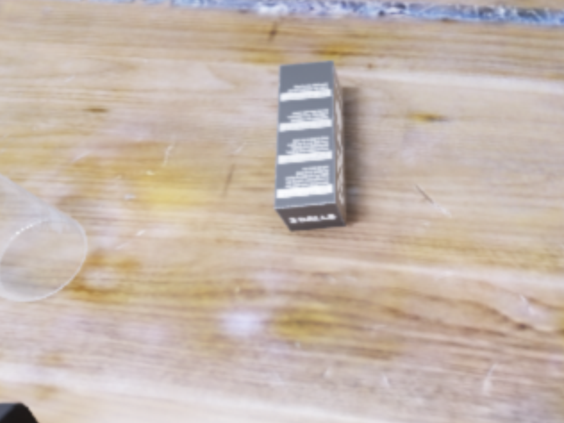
From this vantage point, how far off is the golf ball box at (311,132)? Give it in m.
0.388 m
Is the surface at (357,311) farther from the camera than the surface at (304,47), or is it the other way around?
the surface at (304,47)
What's the camera's distance to the clear beaker at (27,259)? Give it in m.
0.401 m
